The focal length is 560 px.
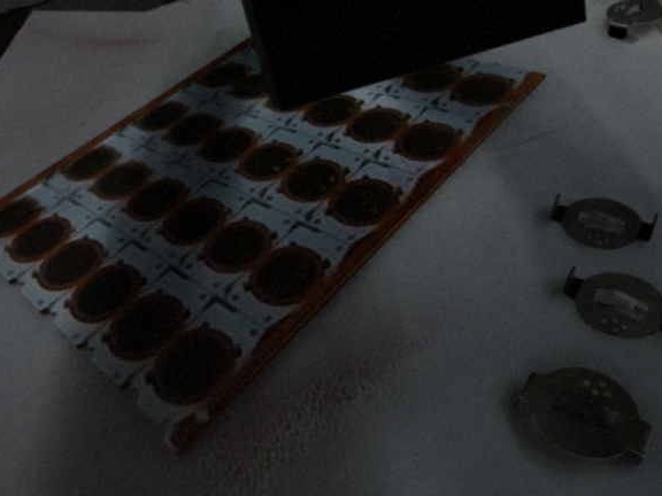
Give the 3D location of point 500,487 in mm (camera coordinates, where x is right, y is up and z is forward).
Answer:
(29, -41, 96)

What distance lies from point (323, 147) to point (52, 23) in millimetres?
207

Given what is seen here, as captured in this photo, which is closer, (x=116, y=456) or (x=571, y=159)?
(x=116, y=456)

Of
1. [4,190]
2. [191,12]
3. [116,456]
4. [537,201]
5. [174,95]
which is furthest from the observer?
[191,12]

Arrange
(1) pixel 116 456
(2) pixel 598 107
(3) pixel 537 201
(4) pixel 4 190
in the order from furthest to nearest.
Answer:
(4) pixel 4 190 → (2) pixel 598 107 → (3) pixel 537 201 → (1) pixel 116 456

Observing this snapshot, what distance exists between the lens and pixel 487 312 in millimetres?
121

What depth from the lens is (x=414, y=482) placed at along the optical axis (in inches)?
3.90

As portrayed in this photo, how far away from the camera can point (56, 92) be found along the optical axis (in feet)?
0.76

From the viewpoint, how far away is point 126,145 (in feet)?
0.62

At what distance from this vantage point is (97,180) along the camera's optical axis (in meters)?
0.18

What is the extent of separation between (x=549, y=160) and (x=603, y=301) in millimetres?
49

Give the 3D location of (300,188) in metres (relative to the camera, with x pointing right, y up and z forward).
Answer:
(-0.009, 0.017, 0.157)

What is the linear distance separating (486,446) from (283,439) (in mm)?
38

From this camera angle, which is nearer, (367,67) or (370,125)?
(367,67)

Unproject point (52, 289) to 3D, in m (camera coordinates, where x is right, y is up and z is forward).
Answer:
(-0.074, -0.011, 0.144)

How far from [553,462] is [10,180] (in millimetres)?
184

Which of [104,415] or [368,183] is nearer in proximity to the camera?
[104,415]

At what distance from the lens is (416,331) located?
0.12 metres

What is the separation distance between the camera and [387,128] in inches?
6.72

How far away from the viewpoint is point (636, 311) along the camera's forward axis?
116 mm

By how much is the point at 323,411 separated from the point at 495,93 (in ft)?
0.38

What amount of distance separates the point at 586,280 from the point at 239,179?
9.6 cm

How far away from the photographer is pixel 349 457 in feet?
0.34
